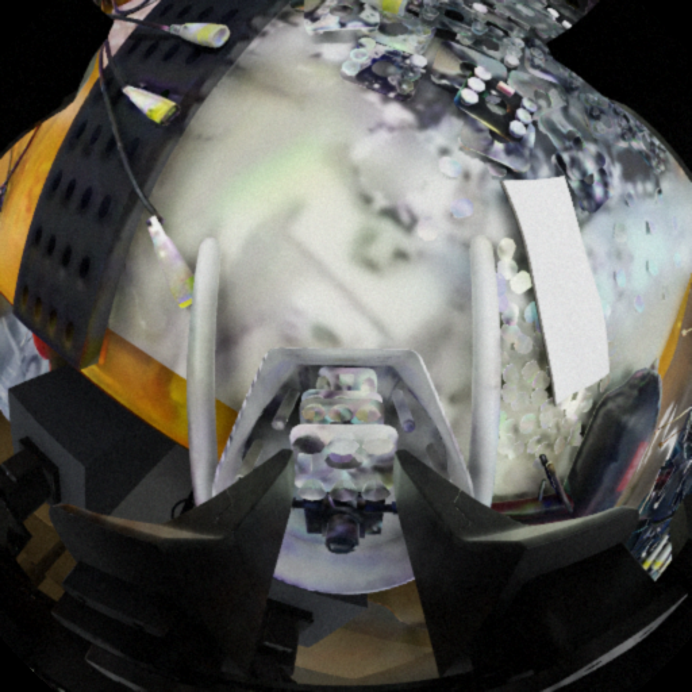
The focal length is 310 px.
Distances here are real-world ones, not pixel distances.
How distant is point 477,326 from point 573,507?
0.169 m

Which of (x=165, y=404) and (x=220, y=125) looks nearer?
(x=220, y=125)

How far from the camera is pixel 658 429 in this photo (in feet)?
0.557

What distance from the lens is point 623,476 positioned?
0.475 ft

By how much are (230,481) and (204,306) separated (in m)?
0.090

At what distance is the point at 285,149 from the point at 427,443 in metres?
0.179

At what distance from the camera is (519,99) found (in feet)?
0.406

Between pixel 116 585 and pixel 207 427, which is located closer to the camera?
pixel 116 585

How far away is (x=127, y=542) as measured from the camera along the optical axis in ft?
0.102

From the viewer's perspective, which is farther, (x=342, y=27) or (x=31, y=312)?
(x=31, y=312)

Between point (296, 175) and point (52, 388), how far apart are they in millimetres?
354

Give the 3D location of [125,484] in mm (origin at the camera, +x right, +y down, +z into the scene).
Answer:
(-290, 182, 308)

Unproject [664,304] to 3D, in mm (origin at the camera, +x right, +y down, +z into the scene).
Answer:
(258, -33, 156)

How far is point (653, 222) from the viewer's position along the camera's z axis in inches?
5.62

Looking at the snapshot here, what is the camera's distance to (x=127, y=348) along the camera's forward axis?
17.3 cm

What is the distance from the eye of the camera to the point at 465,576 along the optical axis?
4.5 centimetres

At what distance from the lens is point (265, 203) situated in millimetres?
153
